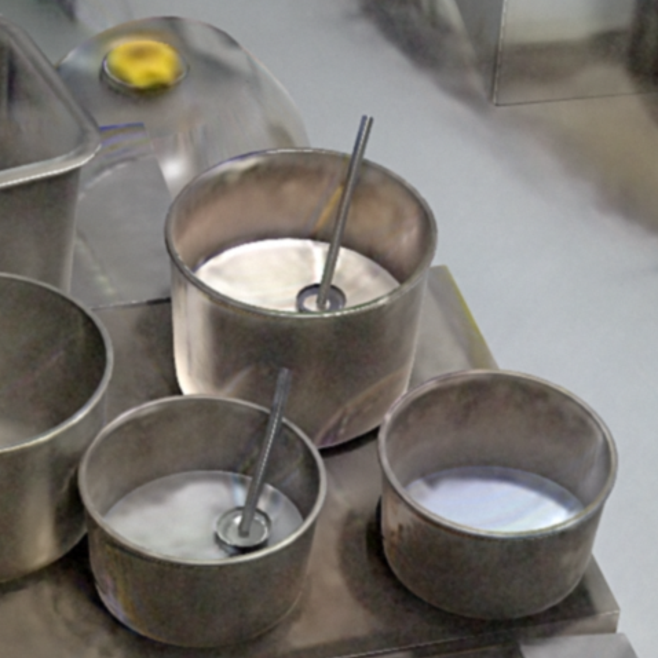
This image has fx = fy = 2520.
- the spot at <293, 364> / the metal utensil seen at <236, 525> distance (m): 0.10
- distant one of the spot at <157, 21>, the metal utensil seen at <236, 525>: spot at <157, 21>
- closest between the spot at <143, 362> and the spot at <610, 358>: spot at <143, 362>
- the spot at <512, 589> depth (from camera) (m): 1.39
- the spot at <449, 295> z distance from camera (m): 1.64
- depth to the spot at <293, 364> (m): 1.46
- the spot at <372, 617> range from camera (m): 1.41
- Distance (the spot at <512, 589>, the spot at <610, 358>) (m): 1.45
